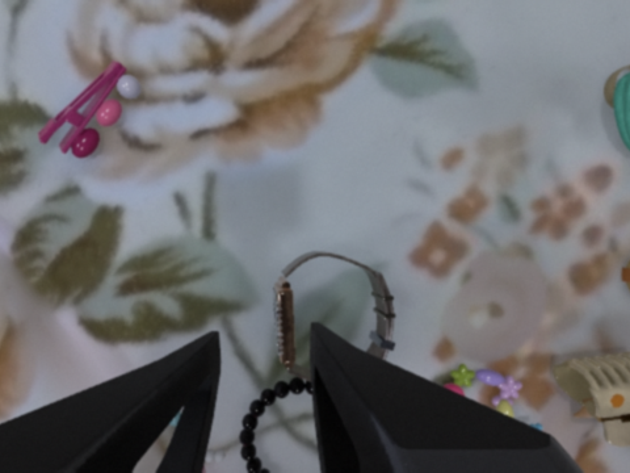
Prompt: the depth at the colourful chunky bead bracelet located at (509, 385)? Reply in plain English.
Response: The z-distance from the camera to the colourful chunky bead bracelet located at (509, 385) is 17.2 cm.

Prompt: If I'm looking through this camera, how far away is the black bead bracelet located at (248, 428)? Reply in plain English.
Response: In camera coordinates, the black bead bracelet located at (248, 428) has a depth of 16.0 cm.

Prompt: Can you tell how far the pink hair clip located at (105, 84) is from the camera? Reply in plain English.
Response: The pink hair clip located at (105, 84) appears at a camera distance of 14.7 cm.

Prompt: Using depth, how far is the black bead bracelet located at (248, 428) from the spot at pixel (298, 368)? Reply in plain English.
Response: The straight-line distance between the black bead bracelet located at (248, 428) and the spot at pixel (298, 368) is 3.9 cm.

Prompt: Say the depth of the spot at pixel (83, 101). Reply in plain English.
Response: The picture puts the spot at pixel (83, 101) at a depth of 14.0 cm.

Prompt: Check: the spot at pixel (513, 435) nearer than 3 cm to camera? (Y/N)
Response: N

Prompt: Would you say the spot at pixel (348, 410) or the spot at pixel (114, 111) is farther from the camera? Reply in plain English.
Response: Comparing the spot at pixel (114, 111) and the spot at pixel (348, 410), the more distant object is the spot at pixel (114, 111).

